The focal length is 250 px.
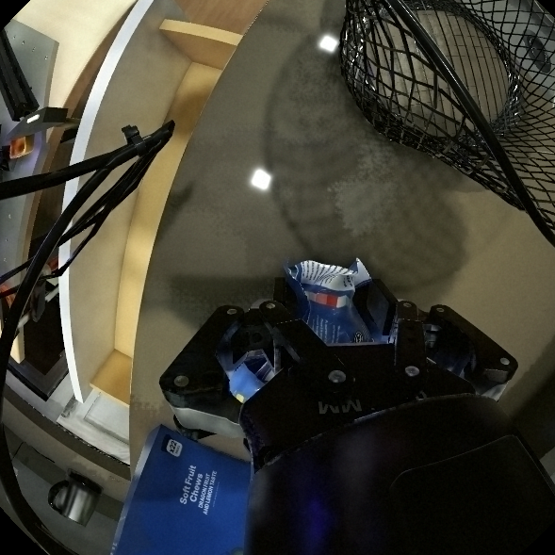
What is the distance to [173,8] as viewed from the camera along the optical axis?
131mm

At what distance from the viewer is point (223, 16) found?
660 mm

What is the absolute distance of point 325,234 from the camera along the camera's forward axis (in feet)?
0.497

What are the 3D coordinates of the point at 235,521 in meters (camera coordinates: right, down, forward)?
(-0.053, 0.291, 0.202)

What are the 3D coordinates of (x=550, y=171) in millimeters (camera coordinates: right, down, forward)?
(237, -90, 113)

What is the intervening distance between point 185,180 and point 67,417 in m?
0.778

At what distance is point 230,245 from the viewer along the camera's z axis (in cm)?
15.7

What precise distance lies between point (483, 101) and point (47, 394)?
103.7 cm

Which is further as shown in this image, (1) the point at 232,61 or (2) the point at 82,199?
(1) the point at 232,61

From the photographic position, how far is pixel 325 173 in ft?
0.446

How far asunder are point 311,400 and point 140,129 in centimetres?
31.4

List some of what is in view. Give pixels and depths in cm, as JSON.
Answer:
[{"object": "black wire mesh basket", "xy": [424, 38], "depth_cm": 2.4}]

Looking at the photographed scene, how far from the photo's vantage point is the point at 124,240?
33.5cm

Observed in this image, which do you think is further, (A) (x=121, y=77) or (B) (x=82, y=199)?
(A) (x=121, y=77)

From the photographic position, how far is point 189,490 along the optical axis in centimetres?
20.7

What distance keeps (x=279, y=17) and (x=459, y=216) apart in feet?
0.571

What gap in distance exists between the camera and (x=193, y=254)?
0.526 feet
